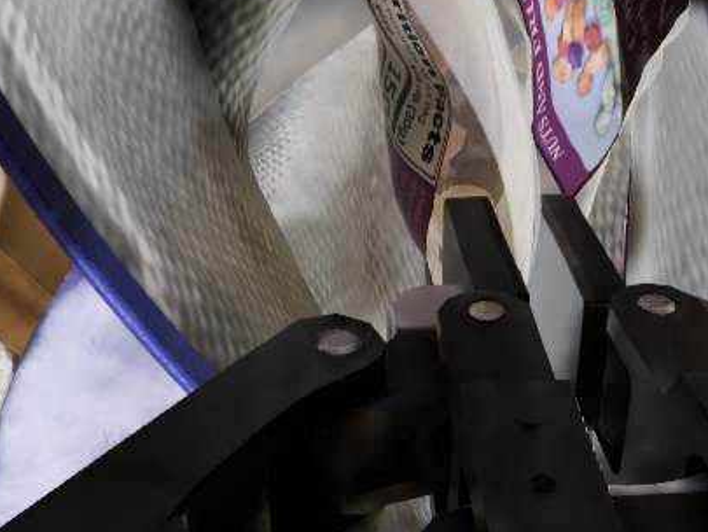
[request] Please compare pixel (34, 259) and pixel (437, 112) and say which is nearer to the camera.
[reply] pixel (437, 112)
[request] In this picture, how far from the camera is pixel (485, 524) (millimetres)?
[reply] 87
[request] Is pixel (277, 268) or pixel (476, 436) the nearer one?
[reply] pixel (476, 436)
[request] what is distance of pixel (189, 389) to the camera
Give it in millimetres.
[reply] 234
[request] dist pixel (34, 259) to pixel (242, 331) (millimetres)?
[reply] 304
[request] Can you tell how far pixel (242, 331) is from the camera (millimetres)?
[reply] 293
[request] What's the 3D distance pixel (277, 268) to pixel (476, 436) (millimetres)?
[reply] 316
